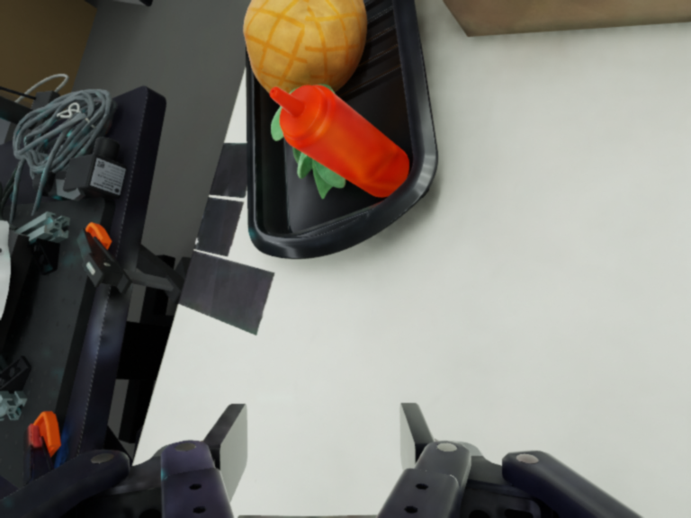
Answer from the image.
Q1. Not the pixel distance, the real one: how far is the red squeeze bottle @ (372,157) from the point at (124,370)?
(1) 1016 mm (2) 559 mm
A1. (2) 559 mm

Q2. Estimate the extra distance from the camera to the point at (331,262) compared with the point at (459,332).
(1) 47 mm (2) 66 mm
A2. (2) 66 mm

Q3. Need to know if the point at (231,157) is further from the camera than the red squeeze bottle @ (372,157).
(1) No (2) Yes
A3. (2) Yes

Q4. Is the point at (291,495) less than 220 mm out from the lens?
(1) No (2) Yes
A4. (1) No

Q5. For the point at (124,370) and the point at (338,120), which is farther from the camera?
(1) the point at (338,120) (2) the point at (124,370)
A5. (2) the point at (124,370)

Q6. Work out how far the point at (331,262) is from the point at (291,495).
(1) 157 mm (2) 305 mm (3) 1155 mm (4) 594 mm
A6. (1) 157 mm

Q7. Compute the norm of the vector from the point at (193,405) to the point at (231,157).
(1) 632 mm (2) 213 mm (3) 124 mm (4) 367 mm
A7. (2) 213 mm

